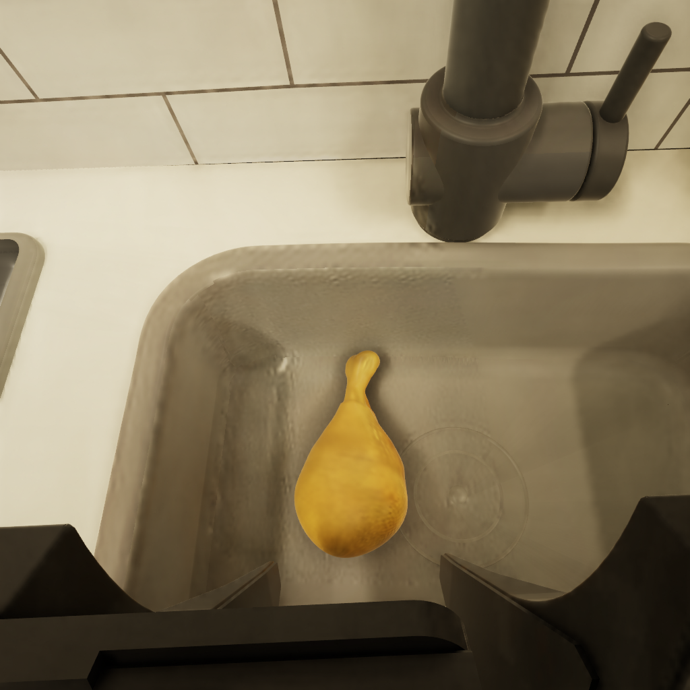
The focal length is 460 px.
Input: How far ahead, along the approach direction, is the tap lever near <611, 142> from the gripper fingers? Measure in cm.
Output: Close to 5.1 centimetres.
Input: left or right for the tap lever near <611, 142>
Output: Going by the photo, right.
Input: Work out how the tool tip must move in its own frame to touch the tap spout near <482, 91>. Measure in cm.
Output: Measured from the fingertips in the tool frame, the tap spout near <482, 91> lies 3.3 centimetres right, 14.0 centimetres up and 3.8 centimetres forward.
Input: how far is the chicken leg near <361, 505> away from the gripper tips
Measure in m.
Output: It's 0.024 metres.
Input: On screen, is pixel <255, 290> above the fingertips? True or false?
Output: True.
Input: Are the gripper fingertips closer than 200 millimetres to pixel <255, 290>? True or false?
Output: true
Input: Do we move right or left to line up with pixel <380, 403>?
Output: Pretty sure it's right.
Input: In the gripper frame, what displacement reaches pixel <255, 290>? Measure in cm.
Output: Using the gripper's own axes, the move from the fingertips to pixel <255, 290> is 4.0 centimetres left, 7.0 centimetres up and 7.5 centimetres forward.
